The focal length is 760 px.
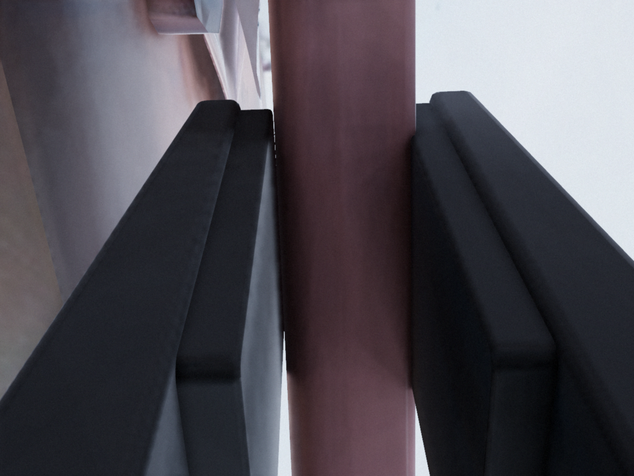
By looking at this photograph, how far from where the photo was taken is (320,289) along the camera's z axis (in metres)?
0.07

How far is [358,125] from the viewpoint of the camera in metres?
0.06

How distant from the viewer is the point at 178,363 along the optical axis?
0.116 feet

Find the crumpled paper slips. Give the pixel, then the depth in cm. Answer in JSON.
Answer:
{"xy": [248, 25], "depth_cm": 20.2}

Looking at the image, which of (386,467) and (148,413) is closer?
(148,413)

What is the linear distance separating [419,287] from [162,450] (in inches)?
1.28

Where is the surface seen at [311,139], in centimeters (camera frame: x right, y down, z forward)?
(0.0, -0.8, 6.1)

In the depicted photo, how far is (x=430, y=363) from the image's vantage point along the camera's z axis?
5.6 centimetres

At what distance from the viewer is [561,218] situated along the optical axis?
0.150 ft

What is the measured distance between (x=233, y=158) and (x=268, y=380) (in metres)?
0.02

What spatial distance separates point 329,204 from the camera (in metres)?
0.06

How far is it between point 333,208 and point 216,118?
0.01 meters

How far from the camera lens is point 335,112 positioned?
6.1cm

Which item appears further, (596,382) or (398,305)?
(398,305)

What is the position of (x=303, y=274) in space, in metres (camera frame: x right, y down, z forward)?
(-0.001, 0.003, 0.065)

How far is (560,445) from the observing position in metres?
0.04
